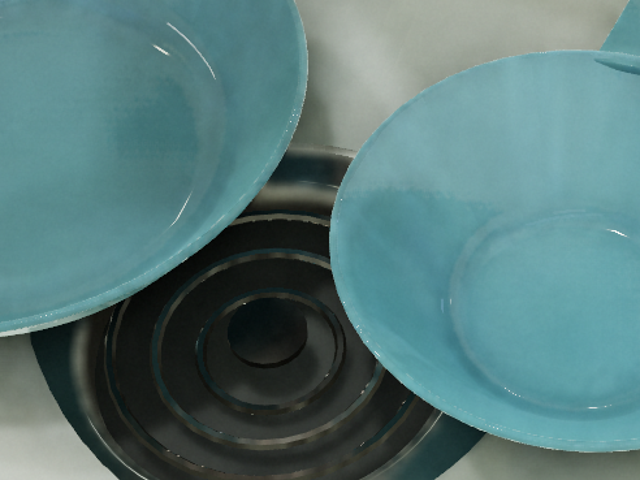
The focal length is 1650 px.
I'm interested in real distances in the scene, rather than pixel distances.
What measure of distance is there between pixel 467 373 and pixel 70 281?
9.3 centimetres

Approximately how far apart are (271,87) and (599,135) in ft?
0.249

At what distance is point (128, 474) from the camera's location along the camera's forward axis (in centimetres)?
34.9

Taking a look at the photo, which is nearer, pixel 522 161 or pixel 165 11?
pixel 522 161

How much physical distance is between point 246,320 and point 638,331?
86mm

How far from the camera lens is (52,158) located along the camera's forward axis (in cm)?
39.8

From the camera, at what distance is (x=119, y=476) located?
0.349 meters

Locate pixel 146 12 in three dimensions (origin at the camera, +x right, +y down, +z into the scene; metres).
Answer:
(-0.044, -0.058, 0.420)

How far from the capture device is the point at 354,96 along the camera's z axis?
409 mm

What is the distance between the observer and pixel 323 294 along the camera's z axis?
0.388 m

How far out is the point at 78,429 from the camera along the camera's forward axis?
356 mm

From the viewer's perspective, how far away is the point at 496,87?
1.205 ft

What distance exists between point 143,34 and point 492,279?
0.115 m

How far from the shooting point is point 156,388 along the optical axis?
368 millimetres

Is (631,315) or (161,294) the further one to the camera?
(161,294)

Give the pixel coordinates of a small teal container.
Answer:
(628, 243)

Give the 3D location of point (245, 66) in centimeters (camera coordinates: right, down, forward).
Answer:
(-1.8, -4.2, 39.7)

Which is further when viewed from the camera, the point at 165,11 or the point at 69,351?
the point at 165,11
